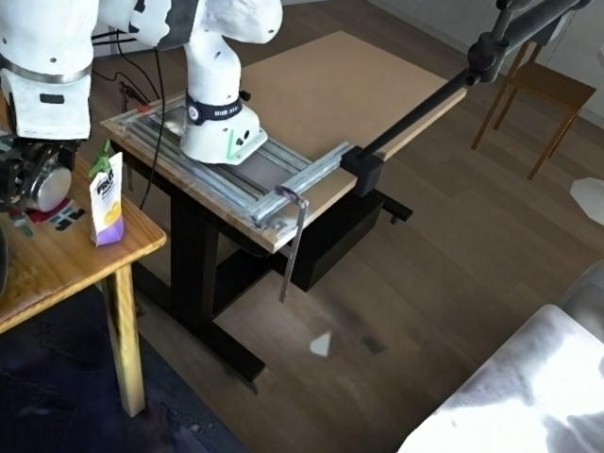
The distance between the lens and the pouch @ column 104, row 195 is 0.58 m.
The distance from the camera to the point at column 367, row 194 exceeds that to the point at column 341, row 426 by 0.45 m.
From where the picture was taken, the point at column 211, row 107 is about 1.03 m away.
